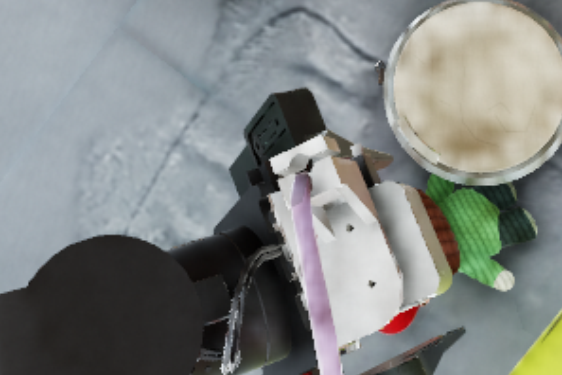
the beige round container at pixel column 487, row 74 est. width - 4.0 inches
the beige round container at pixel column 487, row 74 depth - 22.8 inches
